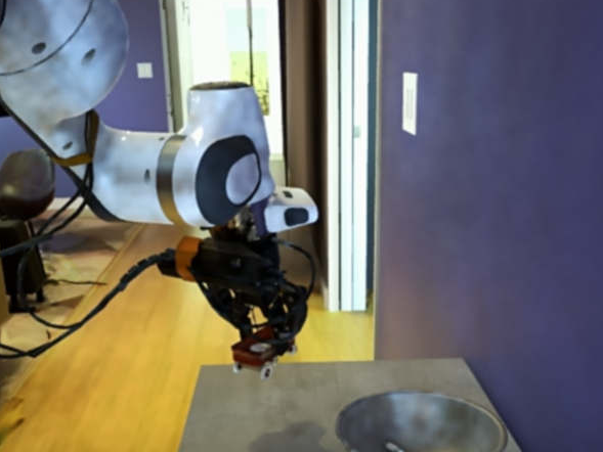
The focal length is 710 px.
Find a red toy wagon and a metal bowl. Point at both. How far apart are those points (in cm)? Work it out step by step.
Red toy wagon: pixel (240, 356), depth ≈ 90.4 cm
Metal bowl: pixel (459, 425), depth ≈ 88.9 cm
Offset in the image plane ≈ 29.0 cm
Depth offset = 90.4 - 88.9 = 1.5 cm
Straight-line distance = √(offset in the image plane² + depth offset²) = √(29.0² + 1.5²) = 29.0 cm
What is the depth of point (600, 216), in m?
0.698
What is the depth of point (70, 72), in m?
0.503
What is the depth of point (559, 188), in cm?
79.2
